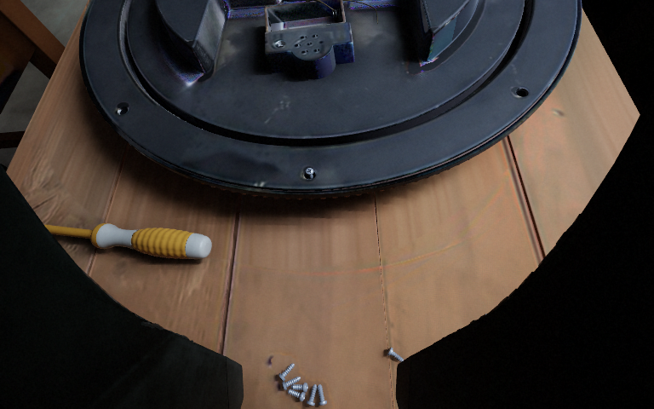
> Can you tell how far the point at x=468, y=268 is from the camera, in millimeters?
188 mm
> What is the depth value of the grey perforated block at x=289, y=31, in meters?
0.211 m
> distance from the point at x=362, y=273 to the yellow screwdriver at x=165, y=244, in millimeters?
120 mm
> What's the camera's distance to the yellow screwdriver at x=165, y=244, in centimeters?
18.9 cm
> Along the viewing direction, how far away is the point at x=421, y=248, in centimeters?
19.5 cm
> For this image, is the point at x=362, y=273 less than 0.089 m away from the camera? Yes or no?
no
